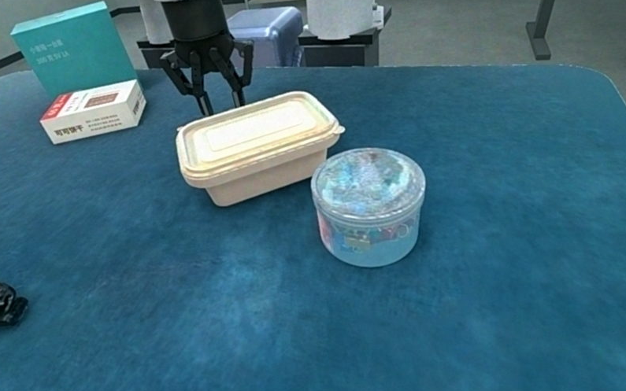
What's the distance to the cookie box at pixel (60, 123) from the camera position?
1. 0.315 m 2. 1.059 m 3. 0.578 m
Answer: 3
What's the distance to the cream lidded food container at pixel (231, 193) from the camera position?
1. 0.405 m 2. 0.256 m
Answer: 1
What's the distance to the surface at (72, 29) from the camera position?
1. 0.612 m 2. 0.290 m
Answer: 1
